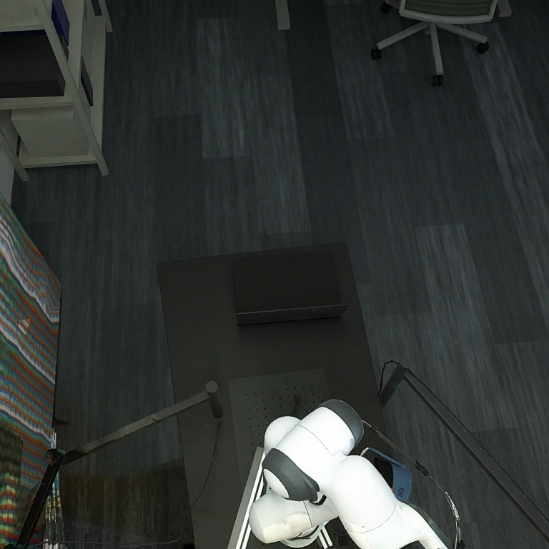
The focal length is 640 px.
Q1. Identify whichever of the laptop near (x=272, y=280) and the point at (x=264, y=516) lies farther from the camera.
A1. The laptop near (x=272, y=280)

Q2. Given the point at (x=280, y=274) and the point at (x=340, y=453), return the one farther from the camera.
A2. The point at (x=280, y=274)

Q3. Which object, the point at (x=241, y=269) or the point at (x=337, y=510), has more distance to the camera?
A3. The point at (x=241, y=269)

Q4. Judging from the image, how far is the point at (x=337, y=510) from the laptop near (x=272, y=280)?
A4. 108 cm

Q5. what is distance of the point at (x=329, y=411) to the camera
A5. 123 cm

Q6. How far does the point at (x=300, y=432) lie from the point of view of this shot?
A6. 120 cm

